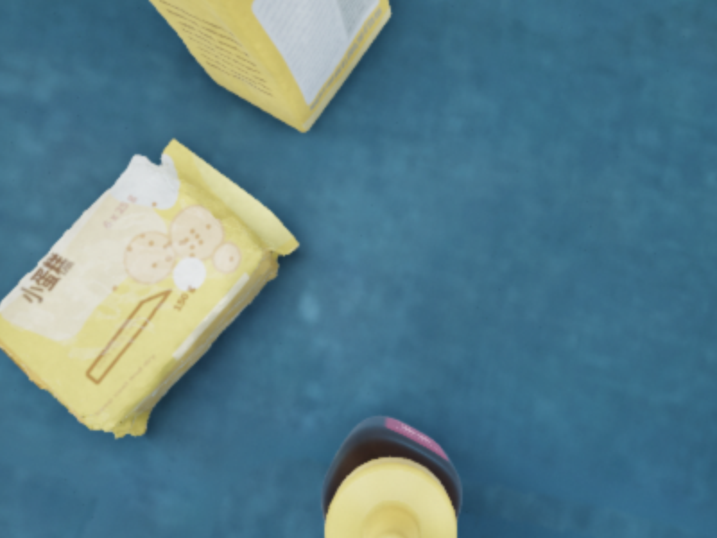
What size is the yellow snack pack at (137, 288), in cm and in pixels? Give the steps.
Actual size: about 14.2 cm
Edge pixels: (49, 392), (229, 180)
Size in pixels = sqrt((229 - 49)^2 + (392 - 180)^2) = 278 px
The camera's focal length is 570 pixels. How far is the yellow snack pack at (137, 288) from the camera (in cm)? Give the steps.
Distance from the camera = focal length * actual size / size in pixels = 570 * 14.2 / 278 = 29.1 cm
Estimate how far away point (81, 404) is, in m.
0.28
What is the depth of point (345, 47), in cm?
33.4
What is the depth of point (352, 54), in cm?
34.5
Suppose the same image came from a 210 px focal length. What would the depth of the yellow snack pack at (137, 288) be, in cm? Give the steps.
Distance from the camera = focal length * actual size / size in pixels = 210 * 14.2 / 278 = 10.7 cm
